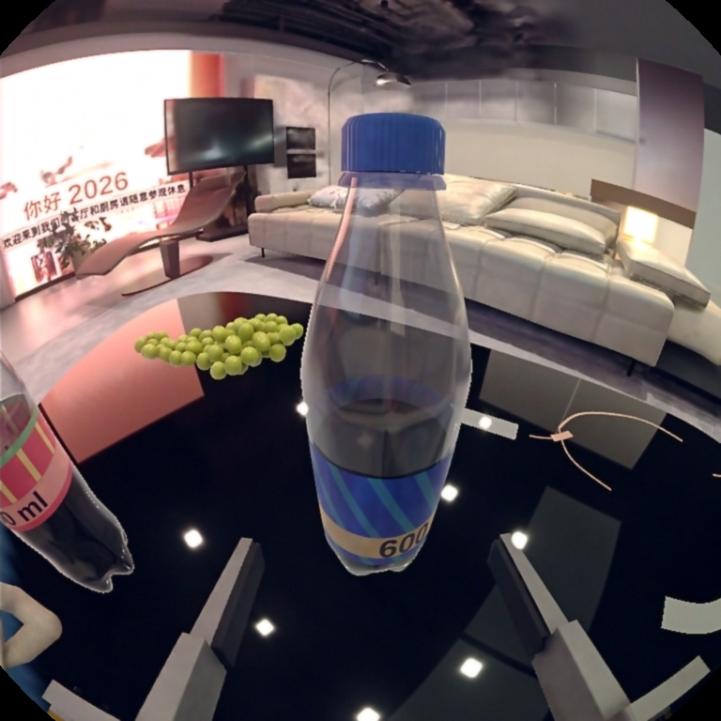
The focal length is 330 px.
Prompt: Horizontal and vertical move so the jaws point at the point at (344, 485) (centimetres)? Count left and up as positive.
Response: 1.2, 1.8

Prompt: The point at (437, 492), left or right of the fingertips, and how much (centimetres)? Positive means left.
Response: -2.7

Prompt: How far do the fingertips need to slide left or right to match up with the point at (385, 528) (centimetres)? Use signs: + is left.
Response: -0.5

Prompt: What's the depth to the point at (437, 492) (centimetres)?
Response: 12.8

